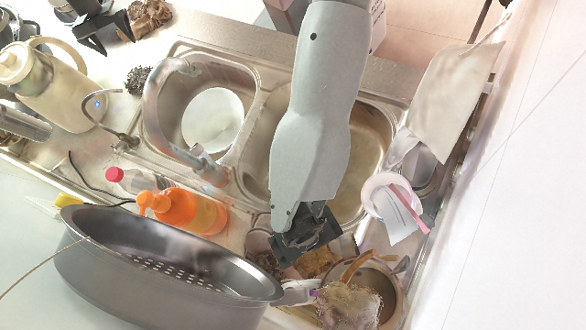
the cream draped cloth at x=429, y=110 camera distance: 47.6 cm
depth to the cylindrical container at x=7, y=118: 95.7 cm
the round container at x=376, y=286 camera distance: 74.3 cm
Euclidean distance the cream electric kettle at x=29, y=86 to the cream draped cloth at x=429, y=110: 90.3 cm
sensor-to-point x=434, y=13 distance: 173.7 cm
the cream electric kettle at x=29, y=86 depth value: 87.2 cm
